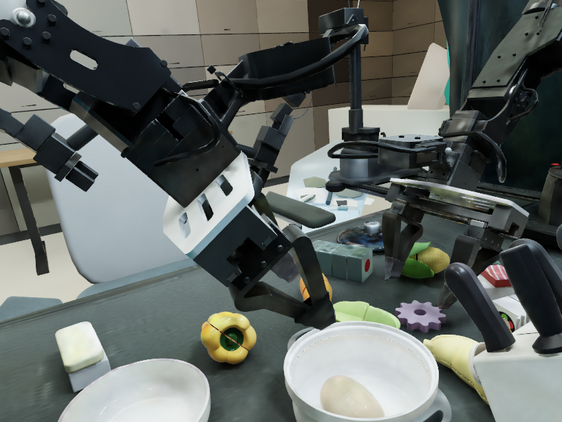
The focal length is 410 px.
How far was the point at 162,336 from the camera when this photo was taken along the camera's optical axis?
46.9 cm

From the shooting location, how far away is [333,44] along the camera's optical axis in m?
0.920

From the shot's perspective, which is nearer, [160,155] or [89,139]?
[160,155]

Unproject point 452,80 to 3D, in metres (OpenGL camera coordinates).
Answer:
(0.411, 0.311, -0.997)

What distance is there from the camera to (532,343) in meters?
0.222

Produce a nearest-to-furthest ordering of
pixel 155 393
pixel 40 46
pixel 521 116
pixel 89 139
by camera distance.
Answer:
pixel 40 46 < pixel 155 393 < pixel 521 116 < pixel 89 139

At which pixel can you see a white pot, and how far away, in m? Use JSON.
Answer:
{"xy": [418, 420], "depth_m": 0.264}

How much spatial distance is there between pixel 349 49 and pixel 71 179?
0.580 m

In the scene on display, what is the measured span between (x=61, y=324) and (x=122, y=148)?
0.385 m

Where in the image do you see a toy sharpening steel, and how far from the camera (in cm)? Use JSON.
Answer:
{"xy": [539, 314], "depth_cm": 20.1}

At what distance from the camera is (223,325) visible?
0.396 metres

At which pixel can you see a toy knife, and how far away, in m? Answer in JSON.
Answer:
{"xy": [461, 283], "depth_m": 0.238}

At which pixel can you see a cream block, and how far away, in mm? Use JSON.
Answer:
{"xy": [72, 346], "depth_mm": 405}

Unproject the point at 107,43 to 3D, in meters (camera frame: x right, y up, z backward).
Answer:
(-0.083, 0.080, -0.201)

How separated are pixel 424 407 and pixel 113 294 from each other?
0.460 meters

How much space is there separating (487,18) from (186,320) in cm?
83.5

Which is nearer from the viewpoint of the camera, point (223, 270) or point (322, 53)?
point (223, 270)

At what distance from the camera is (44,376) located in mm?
416

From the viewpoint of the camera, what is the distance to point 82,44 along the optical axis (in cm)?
19.5

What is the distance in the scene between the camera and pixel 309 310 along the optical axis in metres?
0.244

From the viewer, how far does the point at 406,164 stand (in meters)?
0.374
